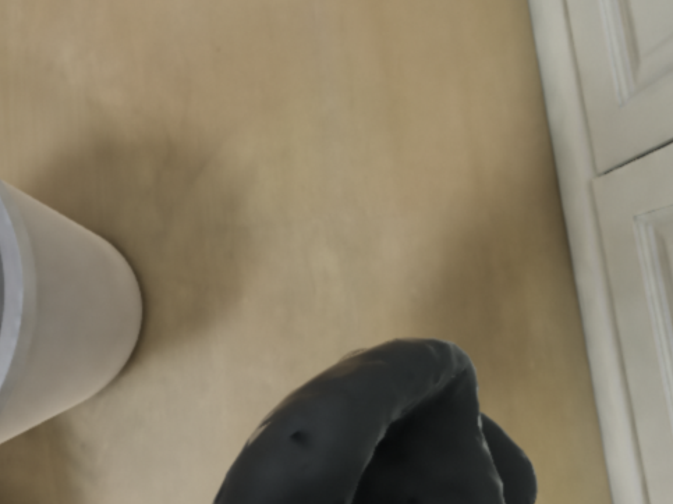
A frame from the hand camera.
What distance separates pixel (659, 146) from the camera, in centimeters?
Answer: around 36.5 centimeters
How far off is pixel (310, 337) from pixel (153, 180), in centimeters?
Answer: around 23.2 centimeters
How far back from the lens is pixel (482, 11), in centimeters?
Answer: around 55.2 centimeters
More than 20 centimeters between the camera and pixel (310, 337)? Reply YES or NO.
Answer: YES
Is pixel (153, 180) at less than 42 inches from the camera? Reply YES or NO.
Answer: YES
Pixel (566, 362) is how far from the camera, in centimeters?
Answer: around 49.8 centimeters
